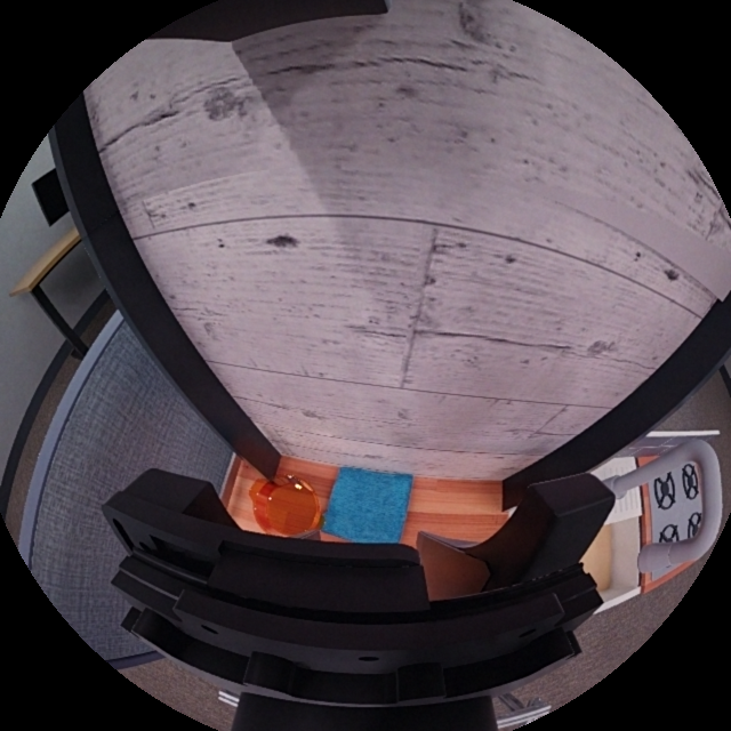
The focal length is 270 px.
With the gripper as reference, the tap spout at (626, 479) sits to the right.
The lateral and vertical move bringing the gripper in line with the spot at (423, 370) is 2.9 cm right and 8.9 cm up.
To point right at the spot at (221, 334), I need to shift 9.0 cm left and 11.0 cm up.
Along the gripper's pointing direction, the tap spout lies ahead of the fingertips by 7.9 cm.
